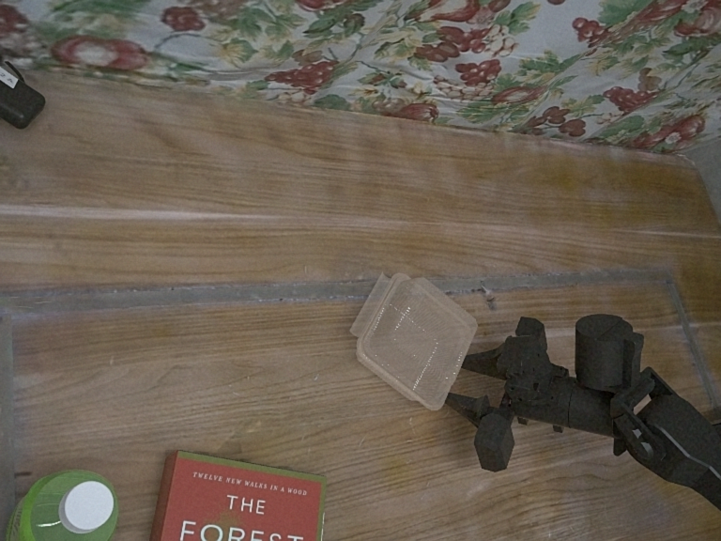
The surface at (683, 113) is less than 3000 mm from camera, true?
[a] Yes
[b] No

[a] Yes

Where along the depth axis is the clear clamshell container @ (409, 311), counting from the camera?
[a] 545 mm
[b] 795 mm

[b] 795 mm

How far does the camera sit from the surface at (299, 540)?
[a] 341 mm
[b] 674 mm

[b] 674 mm

